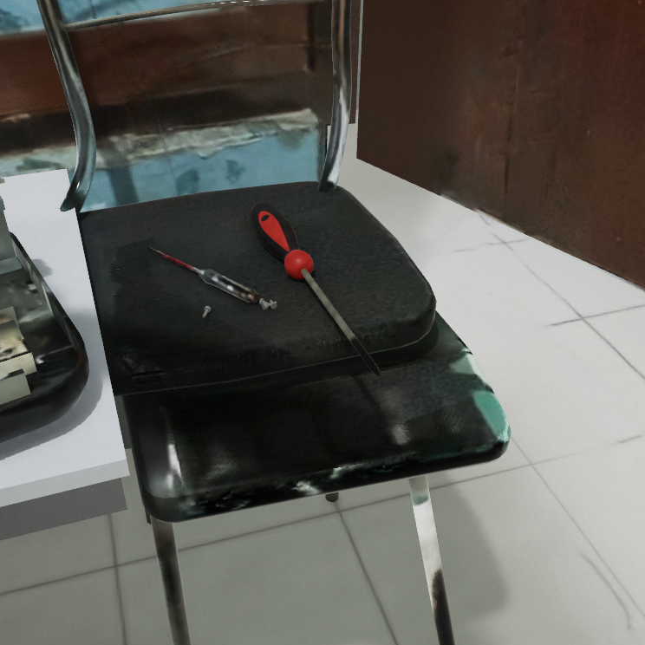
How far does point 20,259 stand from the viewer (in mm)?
629

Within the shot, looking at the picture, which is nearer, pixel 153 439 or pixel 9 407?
pixel 9 407

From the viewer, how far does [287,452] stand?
57.2 cm

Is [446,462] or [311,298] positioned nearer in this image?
[446,462]

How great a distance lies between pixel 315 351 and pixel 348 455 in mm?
91

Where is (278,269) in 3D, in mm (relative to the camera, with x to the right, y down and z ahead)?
(-39, -48, 681)

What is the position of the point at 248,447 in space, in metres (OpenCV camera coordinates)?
(-0.056, 0.095, 0.575)

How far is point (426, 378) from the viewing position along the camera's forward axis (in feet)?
2.117

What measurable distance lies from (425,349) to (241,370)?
0.580ft

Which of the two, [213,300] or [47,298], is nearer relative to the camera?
[47,298]

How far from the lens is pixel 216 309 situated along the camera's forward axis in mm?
628

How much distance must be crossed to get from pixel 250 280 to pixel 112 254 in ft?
0.453

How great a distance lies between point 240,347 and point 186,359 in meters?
0.042

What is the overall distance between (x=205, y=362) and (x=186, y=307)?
68mm

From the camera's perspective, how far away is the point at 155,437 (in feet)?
1.911

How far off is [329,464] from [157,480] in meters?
0.126

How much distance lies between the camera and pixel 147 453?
56.8cm

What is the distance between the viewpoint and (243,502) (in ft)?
1.819

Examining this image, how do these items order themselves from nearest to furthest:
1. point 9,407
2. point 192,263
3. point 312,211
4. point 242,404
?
point 9,407 → point 242,404 → point 192,263 → point 312,211

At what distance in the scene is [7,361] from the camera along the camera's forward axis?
496mm

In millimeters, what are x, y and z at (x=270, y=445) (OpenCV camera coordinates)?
(-40, 94, 577)

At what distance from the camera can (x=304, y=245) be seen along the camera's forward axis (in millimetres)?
717

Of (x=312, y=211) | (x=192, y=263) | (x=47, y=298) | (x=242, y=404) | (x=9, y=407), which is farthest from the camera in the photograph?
(x=312, y=211)
